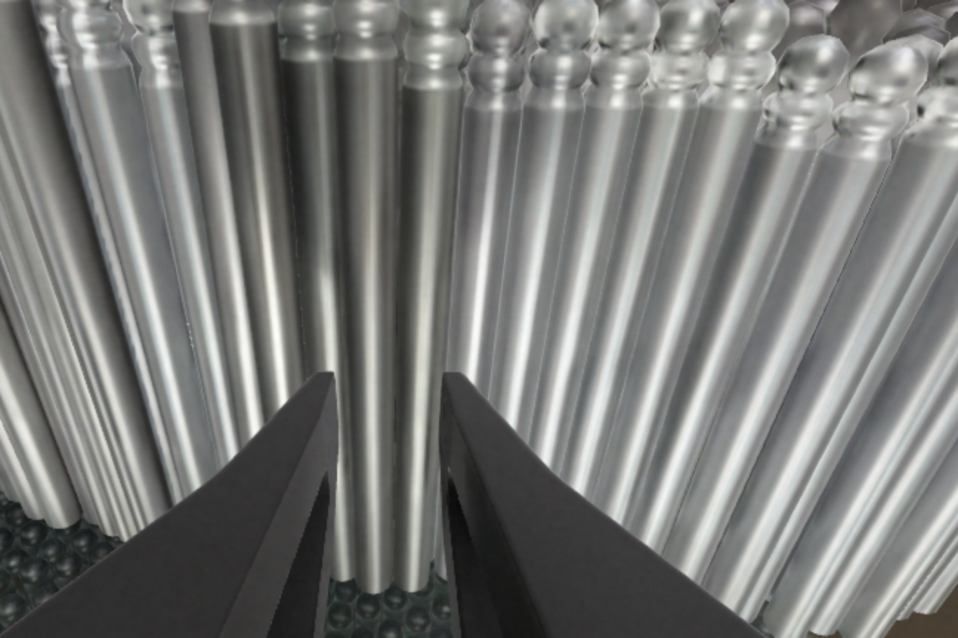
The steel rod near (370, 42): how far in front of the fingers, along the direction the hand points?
17 mm
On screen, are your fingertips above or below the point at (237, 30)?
below
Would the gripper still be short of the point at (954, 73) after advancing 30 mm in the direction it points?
nope
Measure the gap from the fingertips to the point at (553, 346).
41 mm
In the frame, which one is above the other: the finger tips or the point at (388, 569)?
the finger tips
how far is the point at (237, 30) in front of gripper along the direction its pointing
18 mm
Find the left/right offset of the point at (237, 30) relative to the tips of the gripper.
20 mm left
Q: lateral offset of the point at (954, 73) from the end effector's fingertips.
79 mm right
